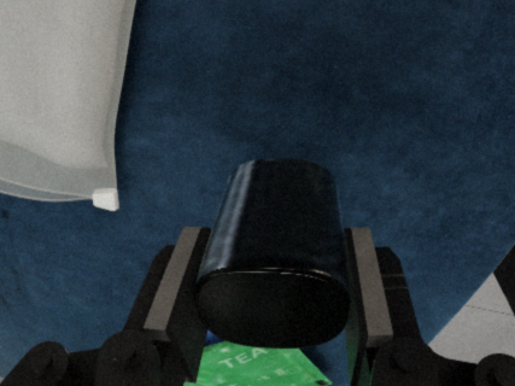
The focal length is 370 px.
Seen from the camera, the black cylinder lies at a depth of 8.0cm.
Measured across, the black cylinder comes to 3.3cm.
